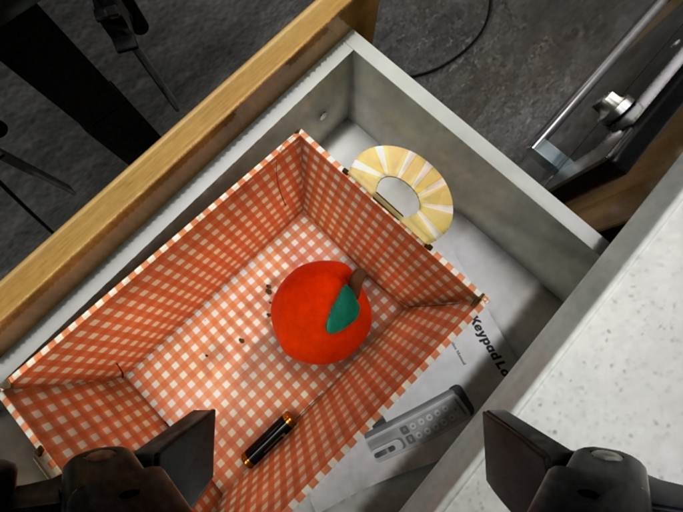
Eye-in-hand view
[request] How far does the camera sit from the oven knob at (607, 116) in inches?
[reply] 16.8 inches
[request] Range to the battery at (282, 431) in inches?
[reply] 11.6 inches
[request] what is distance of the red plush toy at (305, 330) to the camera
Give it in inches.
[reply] 10.0 inches
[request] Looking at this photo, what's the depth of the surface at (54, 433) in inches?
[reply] 9.1 inches
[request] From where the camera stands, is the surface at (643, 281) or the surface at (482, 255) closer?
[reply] the surface at (643, 281)
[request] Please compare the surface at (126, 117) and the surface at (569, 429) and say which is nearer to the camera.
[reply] the surface at (569, 429)
